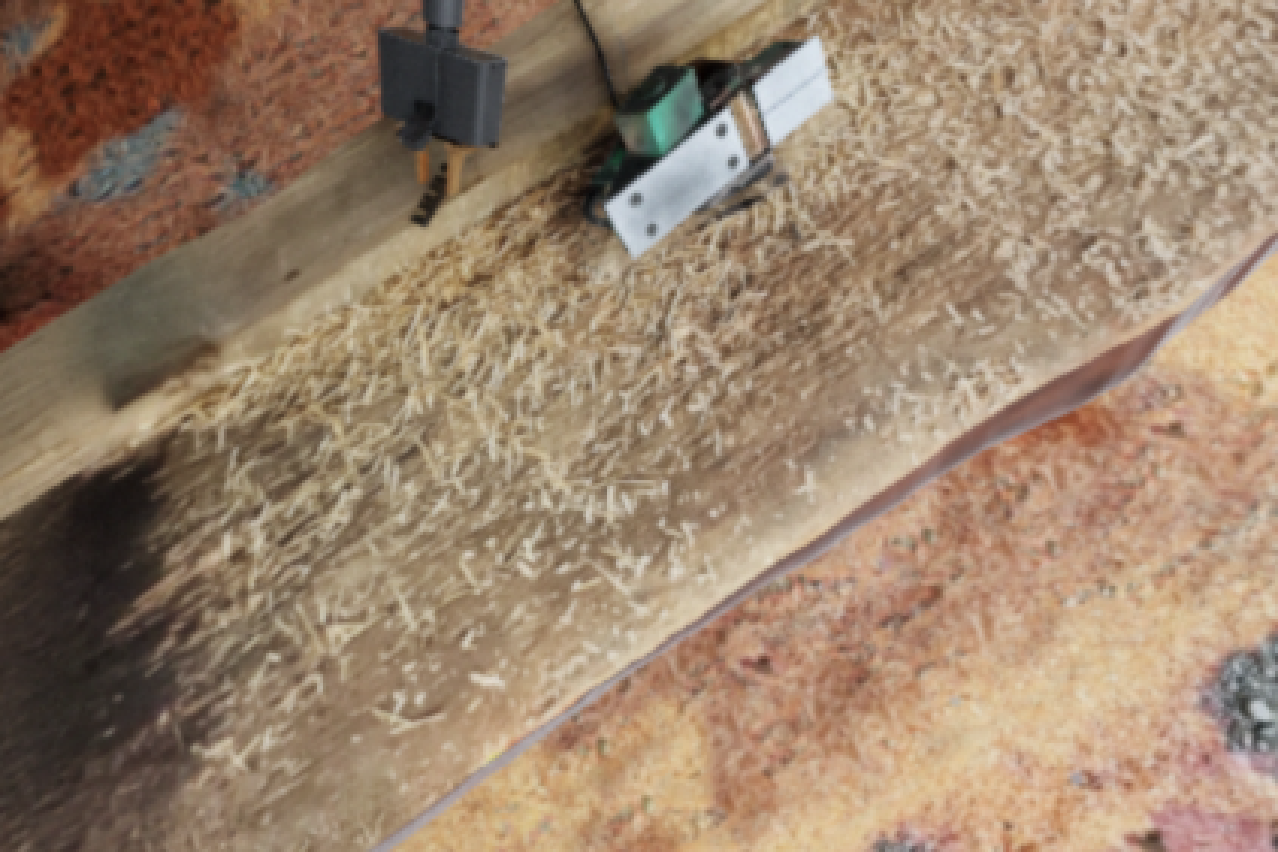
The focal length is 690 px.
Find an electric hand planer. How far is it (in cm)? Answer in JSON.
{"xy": [702, 164], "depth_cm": 75.2}
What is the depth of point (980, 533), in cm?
142.4
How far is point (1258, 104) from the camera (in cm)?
76.0
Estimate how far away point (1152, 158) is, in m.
0.77
